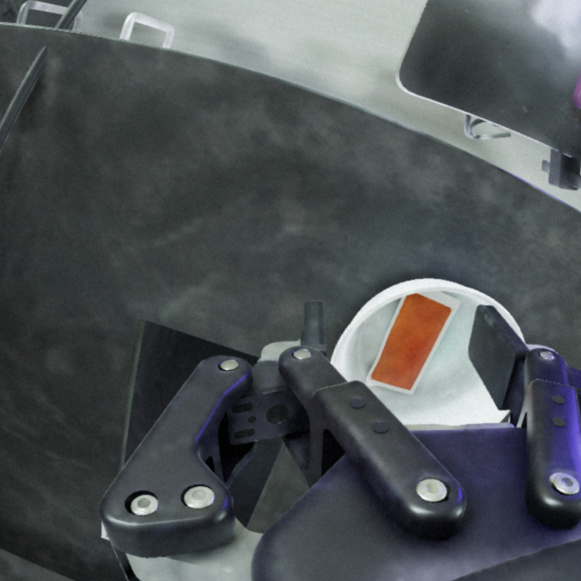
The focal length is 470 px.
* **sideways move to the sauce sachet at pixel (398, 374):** right by 28 millimeters
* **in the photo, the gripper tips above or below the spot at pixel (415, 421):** above
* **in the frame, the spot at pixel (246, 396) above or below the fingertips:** below
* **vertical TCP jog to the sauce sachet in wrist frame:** down by 91 millimeters
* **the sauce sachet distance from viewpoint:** 312 millimeters
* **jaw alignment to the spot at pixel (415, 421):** right by 40 millimeters; down by 120 millimeters
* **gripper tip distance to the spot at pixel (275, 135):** 147 millimeters
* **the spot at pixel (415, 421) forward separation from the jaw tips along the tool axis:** 97 millimeters
